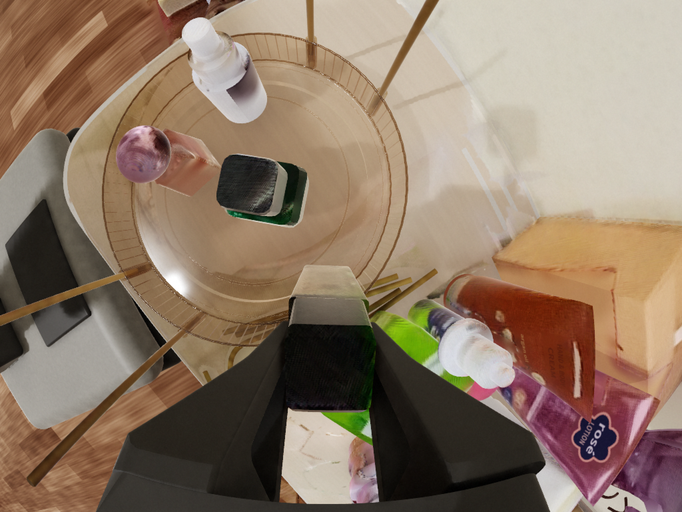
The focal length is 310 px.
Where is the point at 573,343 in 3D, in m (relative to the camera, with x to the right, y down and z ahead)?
(0.126, 0.047, 0.133)

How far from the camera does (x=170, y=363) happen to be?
1.506 ft

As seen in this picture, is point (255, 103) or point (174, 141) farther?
point (255, 103)

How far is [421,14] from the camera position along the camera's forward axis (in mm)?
102

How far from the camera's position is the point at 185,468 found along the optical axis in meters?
0.035

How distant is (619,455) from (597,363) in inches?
3.36

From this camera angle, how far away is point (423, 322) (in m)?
0.251

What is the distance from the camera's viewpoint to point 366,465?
0.834 ft

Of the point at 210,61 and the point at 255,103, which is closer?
the point at 210,61

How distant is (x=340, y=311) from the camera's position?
105mm

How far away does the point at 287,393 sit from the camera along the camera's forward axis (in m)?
0.090

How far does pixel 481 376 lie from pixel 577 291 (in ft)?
0.304

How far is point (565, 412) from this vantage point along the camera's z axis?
159mm

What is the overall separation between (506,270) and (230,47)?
0.940 ft

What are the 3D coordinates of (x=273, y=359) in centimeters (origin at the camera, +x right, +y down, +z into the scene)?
(-1.8, 2.7, 7.7)

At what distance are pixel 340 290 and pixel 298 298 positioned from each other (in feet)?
0.076

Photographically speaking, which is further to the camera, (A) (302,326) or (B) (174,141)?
(B) (174,141)
